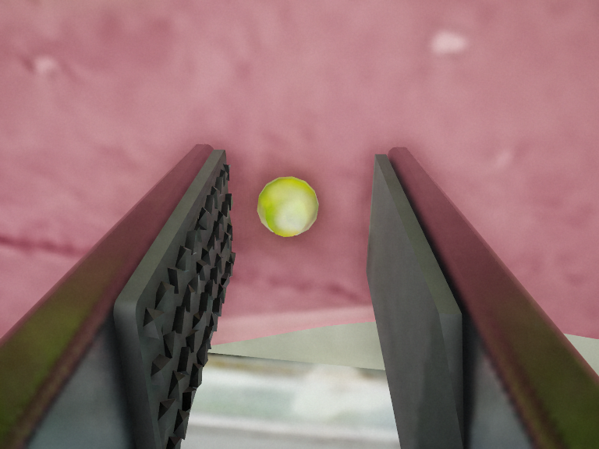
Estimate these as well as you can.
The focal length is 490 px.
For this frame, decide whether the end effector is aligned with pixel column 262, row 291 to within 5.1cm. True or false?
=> True.
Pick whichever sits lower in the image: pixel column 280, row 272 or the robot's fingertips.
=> Pixel column 280, row 272.
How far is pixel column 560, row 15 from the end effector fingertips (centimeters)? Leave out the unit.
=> 5.8
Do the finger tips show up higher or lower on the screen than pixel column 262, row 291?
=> Higher.
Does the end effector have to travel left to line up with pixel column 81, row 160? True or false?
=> True.
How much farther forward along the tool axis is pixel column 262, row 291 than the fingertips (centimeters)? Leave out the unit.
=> 0.9
